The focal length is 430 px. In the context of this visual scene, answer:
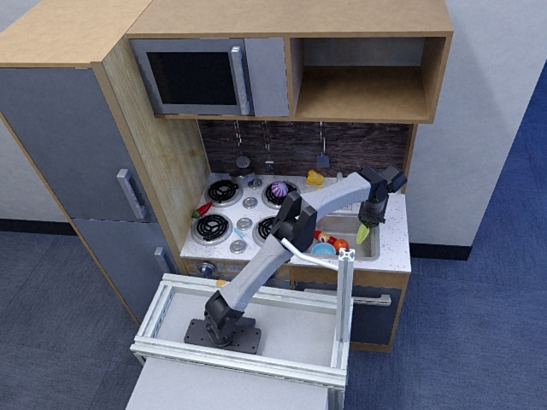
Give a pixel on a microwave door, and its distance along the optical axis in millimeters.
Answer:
(193, 71), 1019 millimeters

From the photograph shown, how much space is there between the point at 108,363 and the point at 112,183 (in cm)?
92.8

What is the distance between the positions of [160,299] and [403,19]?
0.969 metres

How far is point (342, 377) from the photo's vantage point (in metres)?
1.049

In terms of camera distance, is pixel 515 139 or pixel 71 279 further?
pixel 515 139

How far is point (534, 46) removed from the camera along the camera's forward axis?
1.187 m

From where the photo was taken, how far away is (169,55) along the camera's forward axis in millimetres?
999

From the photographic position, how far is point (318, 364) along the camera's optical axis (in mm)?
1099

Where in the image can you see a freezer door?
[59,99]

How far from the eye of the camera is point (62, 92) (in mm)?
960

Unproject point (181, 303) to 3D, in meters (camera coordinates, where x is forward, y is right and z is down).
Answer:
(1.260, -0.269, 0.289)

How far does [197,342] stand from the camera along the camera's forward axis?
1130mm

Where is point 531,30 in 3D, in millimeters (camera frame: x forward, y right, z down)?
(1158, 708, -480)

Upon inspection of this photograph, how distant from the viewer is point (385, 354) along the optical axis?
165.2 cm

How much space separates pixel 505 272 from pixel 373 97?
121.2cm

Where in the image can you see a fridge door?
(140, 271)

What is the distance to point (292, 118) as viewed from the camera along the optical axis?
42.29 inches

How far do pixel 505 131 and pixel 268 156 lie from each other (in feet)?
2.623

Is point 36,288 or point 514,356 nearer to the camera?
point 514,356

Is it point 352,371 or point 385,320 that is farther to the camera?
point 352,371
